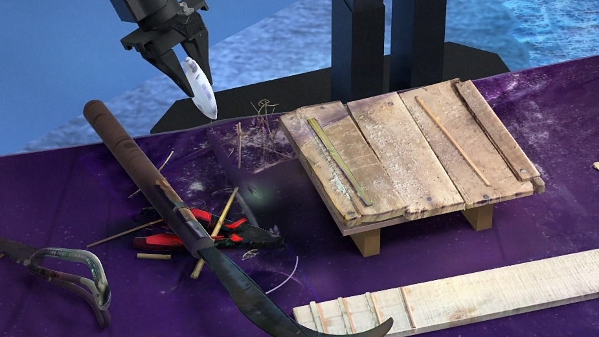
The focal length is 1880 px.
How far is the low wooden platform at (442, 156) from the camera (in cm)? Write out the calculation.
True size: about 25.9 cm
Edge pixels: (314, 186), (514, 140)
Size in the image = sqrt((514 - 314)^2 + (186 - 140)^2) = 205 px
Distance from the camera = focal length * true size / size in the image = 1880 * 25.9 / 205 = 237.5 cm
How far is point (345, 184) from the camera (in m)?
2.22
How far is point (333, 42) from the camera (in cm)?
273.7
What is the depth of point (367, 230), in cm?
219.0
